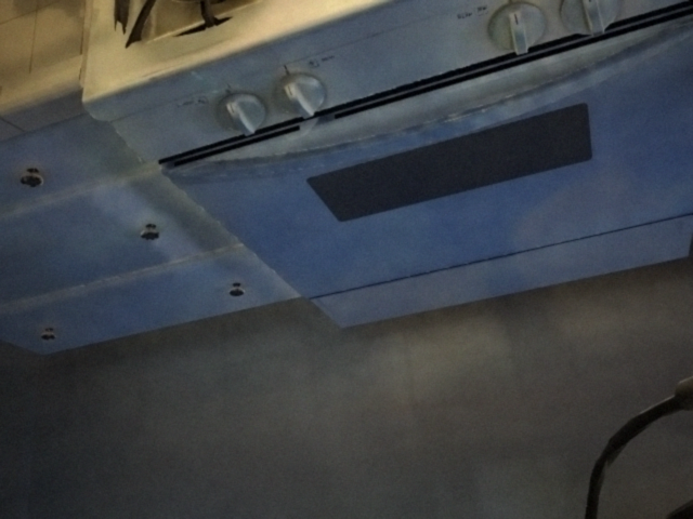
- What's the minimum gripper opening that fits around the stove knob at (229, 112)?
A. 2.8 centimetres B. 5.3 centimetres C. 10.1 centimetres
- B. 5.3 centimetres
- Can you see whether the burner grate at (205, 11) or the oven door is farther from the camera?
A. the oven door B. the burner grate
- A. the oven door
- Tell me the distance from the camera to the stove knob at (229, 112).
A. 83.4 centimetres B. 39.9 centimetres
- A. 83.4 centimetres
